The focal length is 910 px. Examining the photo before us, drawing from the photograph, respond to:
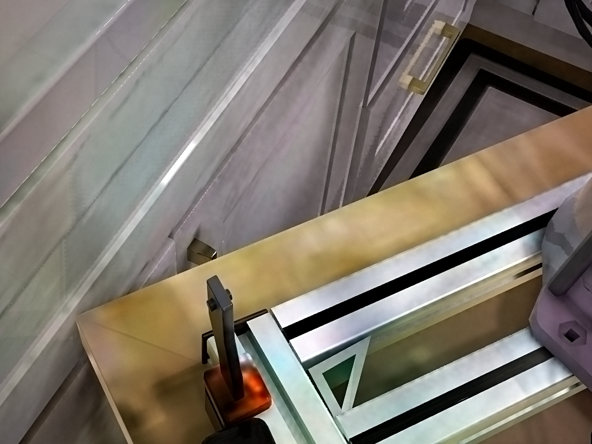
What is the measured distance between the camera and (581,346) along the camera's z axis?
0.490 metres

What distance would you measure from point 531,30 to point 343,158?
78.5cm

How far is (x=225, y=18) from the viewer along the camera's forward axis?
1.850 feet

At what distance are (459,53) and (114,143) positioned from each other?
1.325 m

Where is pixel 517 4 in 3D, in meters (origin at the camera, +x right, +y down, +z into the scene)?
(0.397, -0.390, 1.628)

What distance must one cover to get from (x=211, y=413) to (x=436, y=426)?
0.121 m

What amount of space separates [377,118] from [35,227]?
0.764 m

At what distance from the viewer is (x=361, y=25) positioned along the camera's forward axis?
900mm

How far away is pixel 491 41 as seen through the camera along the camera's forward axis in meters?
1.763

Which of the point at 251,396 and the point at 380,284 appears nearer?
the point at 251,396

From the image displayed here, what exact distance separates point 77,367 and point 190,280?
0.100 meters

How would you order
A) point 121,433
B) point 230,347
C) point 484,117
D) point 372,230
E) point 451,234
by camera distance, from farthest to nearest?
point 484,117 → point 121,433 → point 372,230 → point 451,234 → point 230,347

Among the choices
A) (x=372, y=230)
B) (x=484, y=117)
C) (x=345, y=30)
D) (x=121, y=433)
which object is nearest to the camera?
(x=372, y=230)

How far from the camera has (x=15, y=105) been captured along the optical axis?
380 millimetres

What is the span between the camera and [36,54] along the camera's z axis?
1.304 feet

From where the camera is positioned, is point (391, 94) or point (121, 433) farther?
point (391, 94)

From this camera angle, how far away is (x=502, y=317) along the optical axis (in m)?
0.557

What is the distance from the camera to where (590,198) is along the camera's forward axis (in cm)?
48.7

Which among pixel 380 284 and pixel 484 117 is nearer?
pixel 380 284

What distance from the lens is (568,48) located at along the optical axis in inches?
67.77

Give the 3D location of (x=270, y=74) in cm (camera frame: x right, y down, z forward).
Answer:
(-2.0, -11.3, 69.9)

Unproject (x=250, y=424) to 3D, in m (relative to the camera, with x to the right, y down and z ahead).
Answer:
(-0.023, 0.101, 0.451)

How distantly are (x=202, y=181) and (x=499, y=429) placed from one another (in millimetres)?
276
